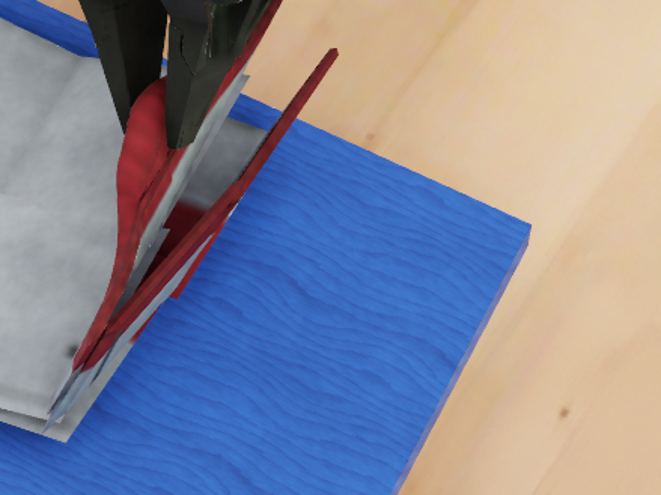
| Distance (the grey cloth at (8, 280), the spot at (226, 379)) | 9 centimeters |
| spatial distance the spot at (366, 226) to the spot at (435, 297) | 4 centimeters |
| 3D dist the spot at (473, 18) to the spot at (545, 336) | 15 centimeters |
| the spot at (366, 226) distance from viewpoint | 149 centimeters |
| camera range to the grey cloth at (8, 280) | 144 centimeters |
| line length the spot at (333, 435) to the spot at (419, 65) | 22 centimeters |
